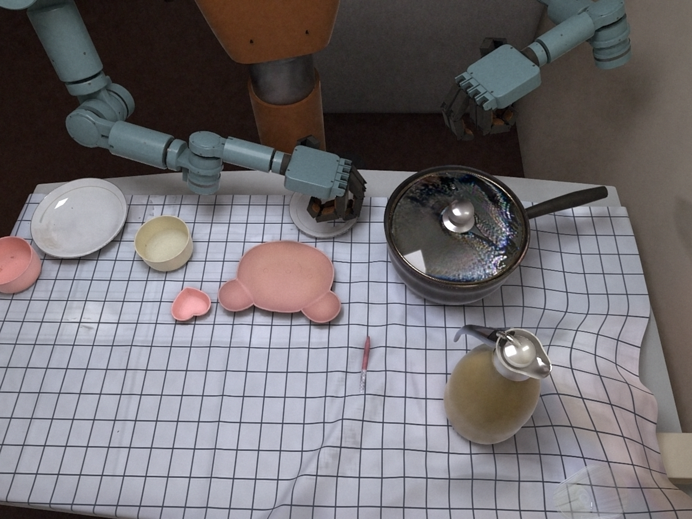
1. Guess how far the pink bear-shaped plate at (310, 272) is from the lens. Report lengths in m.
1.123
2. Guess how far the clear container at (586, 501) is from the lens. Report lengths in m.
0.901
3. Guess how far the gold thermos jug at (517, 367) is from the lens. Report lengths in m.
0.747
